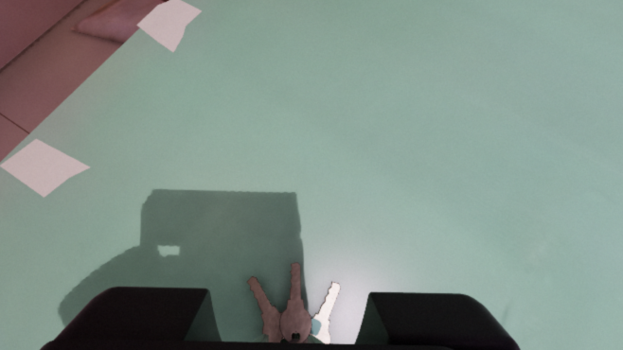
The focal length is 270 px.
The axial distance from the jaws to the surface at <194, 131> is nine centimetres.
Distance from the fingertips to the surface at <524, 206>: eighteen centimetres.
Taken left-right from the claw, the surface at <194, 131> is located seven centimetres to the left.
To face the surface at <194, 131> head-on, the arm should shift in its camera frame up.
